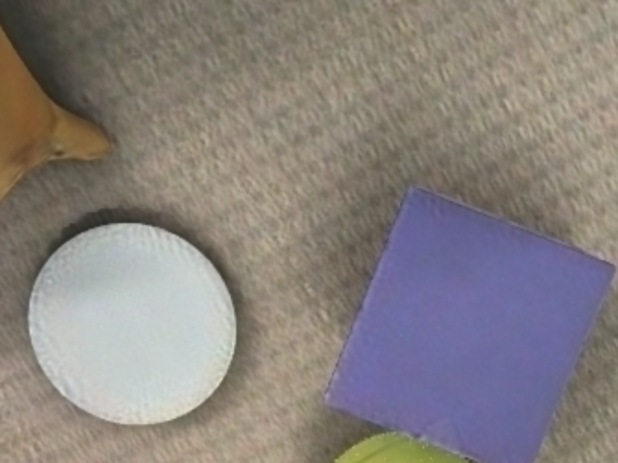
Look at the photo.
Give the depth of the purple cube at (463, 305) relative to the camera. ~242mm
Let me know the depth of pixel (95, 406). ~326mm
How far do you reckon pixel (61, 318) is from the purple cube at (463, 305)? ~160mm
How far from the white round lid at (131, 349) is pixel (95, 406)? ~27mm
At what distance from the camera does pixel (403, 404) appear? ~249mm
